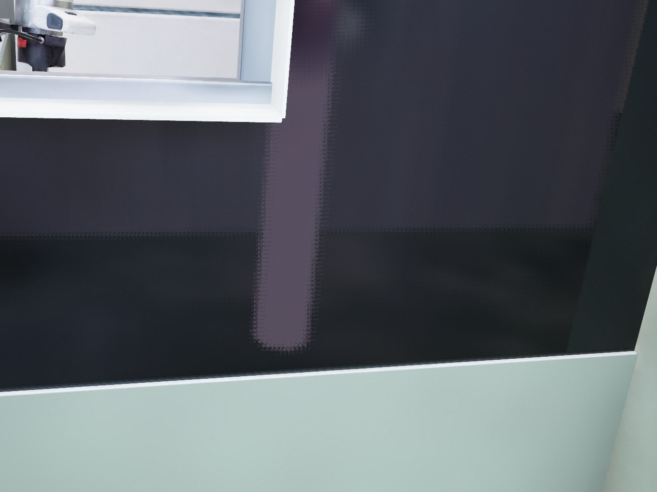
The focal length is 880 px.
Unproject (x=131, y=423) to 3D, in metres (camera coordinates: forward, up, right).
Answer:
(0.997, -0.201, -0.223)

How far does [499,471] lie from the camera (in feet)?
3.884

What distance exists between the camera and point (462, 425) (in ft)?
3.719

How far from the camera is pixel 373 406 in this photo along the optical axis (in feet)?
3.550

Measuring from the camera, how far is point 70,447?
3.242 feet

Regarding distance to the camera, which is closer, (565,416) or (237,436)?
(237,436)

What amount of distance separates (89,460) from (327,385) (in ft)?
0.939

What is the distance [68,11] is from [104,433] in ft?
2.364

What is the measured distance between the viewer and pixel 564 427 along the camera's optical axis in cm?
118.5

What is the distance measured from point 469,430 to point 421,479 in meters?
0.091

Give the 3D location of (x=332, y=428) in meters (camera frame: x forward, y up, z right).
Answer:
(1.078, -0.224, 0.005)

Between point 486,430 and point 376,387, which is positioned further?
point 486,430

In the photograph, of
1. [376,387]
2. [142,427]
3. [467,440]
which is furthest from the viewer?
[467,440]

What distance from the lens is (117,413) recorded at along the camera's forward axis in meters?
0.987

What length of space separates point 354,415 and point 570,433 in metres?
0.320

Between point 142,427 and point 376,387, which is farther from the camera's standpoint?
point 376,387

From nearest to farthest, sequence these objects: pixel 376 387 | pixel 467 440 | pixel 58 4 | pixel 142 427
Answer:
pixel 142 427 → pixel 376 387 → pixel 467 440 → pixel 58 4

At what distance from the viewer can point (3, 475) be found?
97.9 centimetres

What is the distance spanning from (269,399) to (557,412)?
40.1 centimetres

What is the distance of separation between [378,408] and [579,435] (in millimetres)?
308

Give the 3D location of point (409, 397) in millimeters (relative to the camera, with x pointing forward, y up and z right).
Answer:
(1092, -189, 100)

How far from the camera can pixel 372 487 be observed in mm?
1133

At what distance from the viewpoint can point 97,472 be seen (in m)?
1.011
